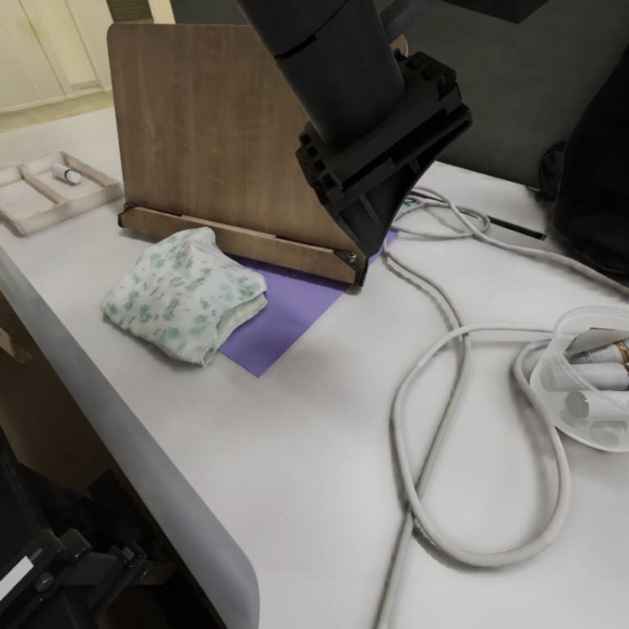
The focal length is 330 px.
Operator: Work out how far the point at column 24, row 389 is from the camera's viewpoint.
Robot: 1188 mm.
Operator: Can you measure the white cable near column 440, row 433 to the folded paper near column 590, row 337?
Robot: 169 mm.
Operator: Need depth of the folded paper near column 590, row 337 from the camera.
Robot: 312 mm.
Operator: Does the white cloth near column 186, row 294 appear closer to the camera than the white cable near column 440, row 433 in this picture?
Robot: Nope.
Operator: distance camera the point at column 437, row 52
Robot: 623 mm.
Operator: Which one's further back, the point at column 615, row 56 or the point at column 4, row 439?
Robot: The point at column 615, row 56.
